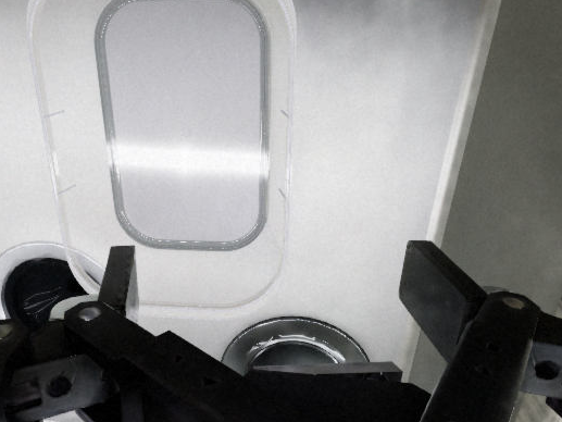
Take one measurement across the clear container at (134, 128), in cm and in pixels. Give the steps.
Physical size: about 13.0 cm
Edge pixels: (42, 125), (293, 125)
Size in the image = 293 - 42 = 251 px
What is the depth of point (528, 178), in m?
0.213
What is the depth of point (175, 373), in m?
0.090
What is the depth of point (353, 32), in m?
0.279
